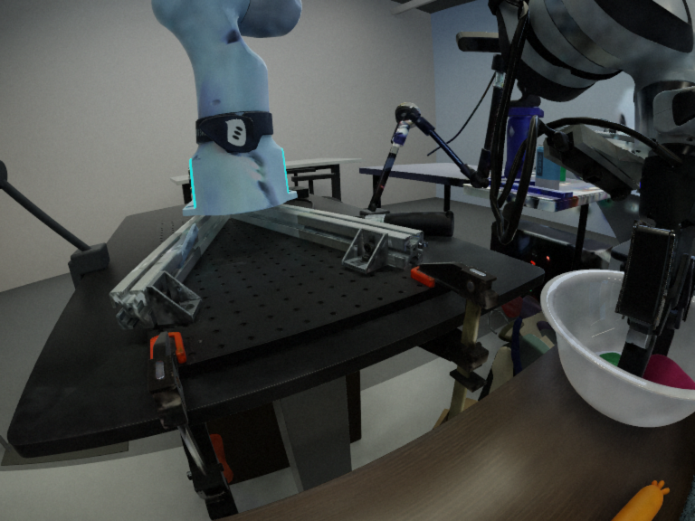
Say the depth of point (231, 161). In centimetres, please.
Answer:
~42.2 centimetres
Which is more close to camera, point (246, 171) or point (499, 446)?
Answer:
Point (499, 446)
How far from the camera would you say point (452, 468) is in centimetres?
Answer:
~17.7 centimetres
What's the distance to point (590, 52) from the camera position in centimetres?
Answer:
~15.8 centimetres
